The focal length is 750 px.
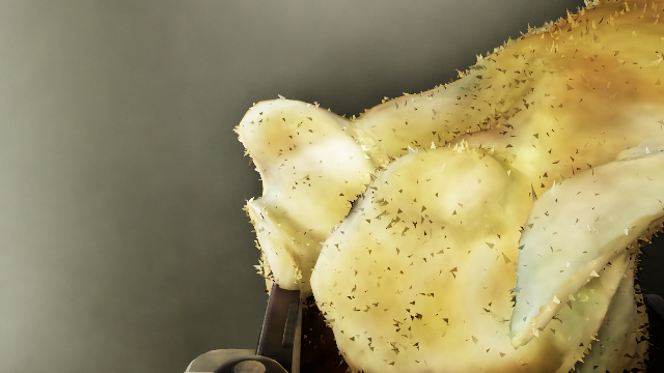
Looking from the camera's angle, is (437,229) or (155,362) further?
(155,362)

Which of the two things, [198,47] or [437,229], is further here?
[198,47]

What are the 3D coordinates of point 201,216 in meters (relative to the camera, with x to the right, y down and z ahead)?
(-0.031, 0.007, 0.178)

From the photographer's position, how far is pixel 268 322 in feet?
0.45

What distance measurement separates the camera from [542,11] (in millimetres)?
165

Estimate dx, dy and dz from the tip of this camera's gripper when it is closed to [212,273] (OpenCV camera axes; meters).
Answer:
(-0.058, -0.007, 0.010)

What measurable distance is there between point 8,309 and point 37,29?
0.229ft

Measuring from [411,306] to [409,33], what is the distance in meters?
0.07

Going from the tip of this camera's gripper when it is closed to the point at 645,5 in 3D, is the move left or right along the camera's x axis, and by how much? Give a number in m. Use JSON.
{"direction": "right", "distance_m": 0.020}

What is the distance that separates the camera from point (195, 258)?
181 millimetres

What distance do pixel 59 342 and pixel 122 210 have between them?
0.04 meters

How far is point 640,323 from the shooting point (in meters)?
0.13

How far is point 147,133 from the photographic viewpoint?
17.3cm

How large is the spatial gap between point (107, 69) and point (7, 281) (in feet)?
0.19

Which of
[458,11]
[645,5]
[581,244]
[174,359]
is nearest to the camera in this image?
[581,244]

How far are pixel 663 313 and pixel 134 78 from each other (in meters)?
0.12

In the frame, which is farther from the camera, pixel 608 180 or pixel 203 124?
pixel 203 124

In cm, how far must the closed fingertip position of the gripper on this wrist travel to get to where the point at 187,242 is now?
6.6

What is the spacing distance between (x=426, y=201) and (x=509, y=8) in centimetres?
6.9

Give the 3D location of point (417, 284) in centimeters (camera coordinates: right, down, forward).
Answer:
(1.4, 1.6, 11.9)

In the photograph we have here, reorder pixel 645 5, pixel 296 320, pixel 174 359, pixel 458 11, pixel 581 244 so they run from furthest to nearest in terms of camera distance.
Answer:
pixel 174 359
pixel 458 11
pixel 296 320
pixel 645 5
pixel 581 244

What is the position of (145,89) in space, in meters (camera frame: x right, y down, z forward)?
(-0.042, -0.022, 0.170)

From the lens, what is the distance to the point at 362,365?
0.408 ft

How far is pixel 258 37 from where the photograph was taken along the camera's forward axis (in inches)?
6.56

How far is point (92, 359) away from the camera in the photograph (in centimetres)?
18.9

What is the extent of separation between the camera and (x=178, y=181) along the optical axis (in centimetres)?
17.6
